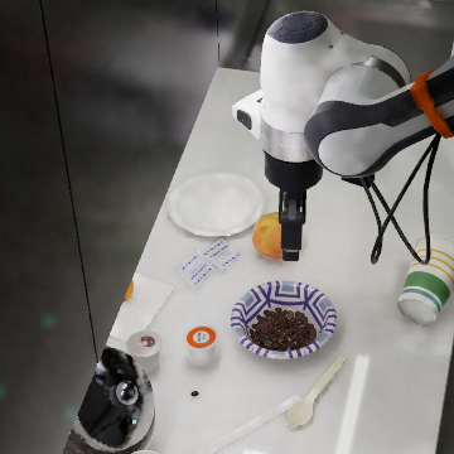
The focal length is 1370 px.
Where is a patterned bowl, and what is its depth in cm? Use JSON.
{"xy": [298, 308], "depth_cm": 202.1}
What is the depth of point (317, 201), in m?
2.20
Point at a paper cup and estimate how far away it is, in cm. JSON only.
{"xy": [421, 290], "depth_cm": 197.5}
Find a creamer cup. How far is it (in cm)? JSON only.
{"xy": [144, 342], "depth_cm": 191.1}
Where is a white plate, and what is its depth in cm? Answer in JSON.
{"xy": [209, 203], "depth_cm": 218.8}
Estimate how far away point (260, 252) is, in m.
2.08
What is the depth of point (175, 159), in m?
1.33
